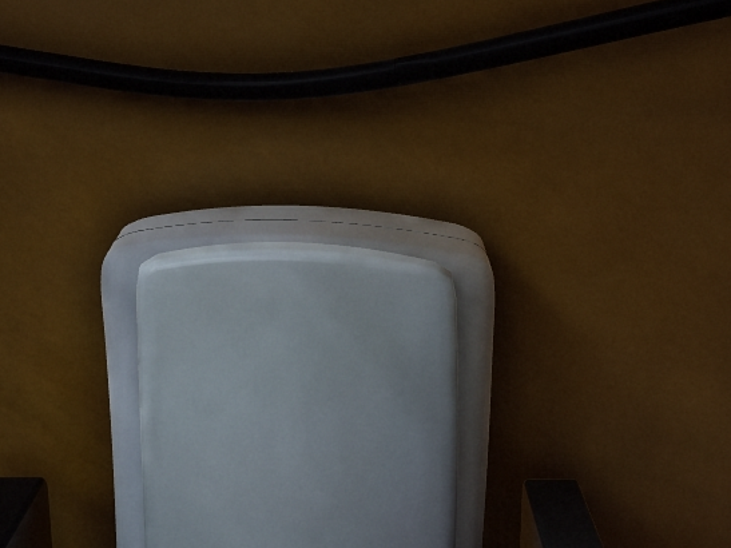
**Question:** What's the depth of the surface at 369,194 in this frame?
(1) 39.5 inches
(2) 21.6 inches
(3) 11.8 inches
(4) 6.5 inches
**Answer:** (4)

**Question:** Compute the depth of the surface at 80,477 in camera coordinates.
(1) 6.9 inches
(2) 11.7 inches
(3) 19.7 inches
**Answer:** (1)

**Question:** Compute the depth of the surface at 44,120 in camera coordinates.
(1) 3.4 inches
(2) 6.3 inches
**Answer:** (2)

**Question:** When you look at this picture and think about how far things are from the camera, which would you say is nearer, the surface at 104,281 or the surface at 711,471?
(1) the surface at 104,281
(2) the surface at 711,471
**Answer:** (1)

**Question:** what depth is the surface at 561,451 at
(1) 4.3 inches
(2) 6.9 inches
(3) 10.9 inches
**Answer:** (2)

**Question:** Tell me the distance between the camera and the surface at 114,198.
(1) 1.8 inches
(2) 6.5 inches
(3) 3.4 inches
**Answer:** (2)

